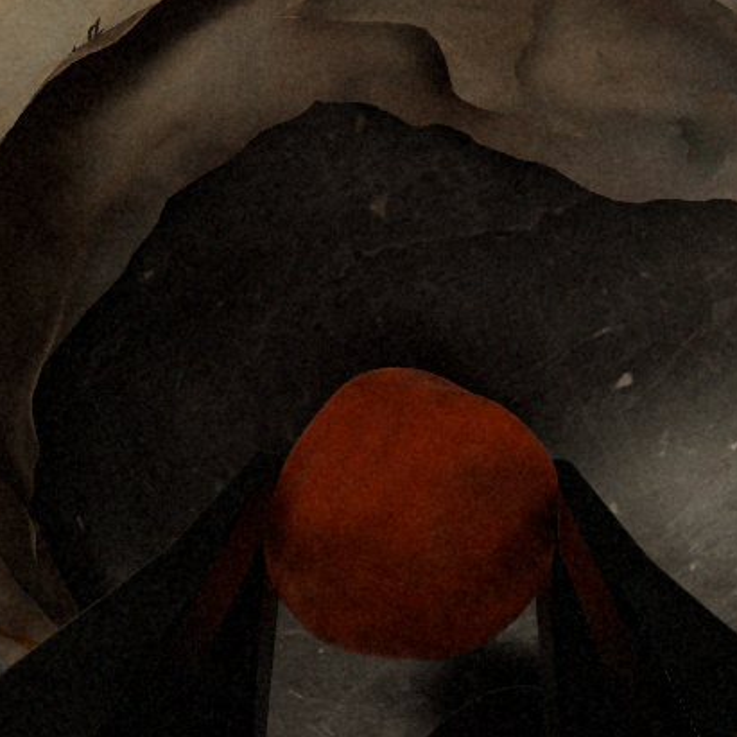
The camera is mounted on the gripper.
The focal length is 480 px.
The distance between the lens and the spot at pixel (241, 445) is 5.4 inches.
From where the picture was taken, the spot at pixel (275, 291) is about 5.0 inches away.
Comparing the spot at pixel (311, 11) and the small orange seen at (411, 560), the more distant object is the spot at pixel (311, 11).
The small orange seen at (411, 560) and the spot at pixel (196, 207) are 4.4 inches apart.
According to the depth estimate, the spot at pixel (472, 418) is 3.2 inches from the camera.
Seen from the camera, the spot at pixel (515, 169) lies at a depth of 4.2 inches.
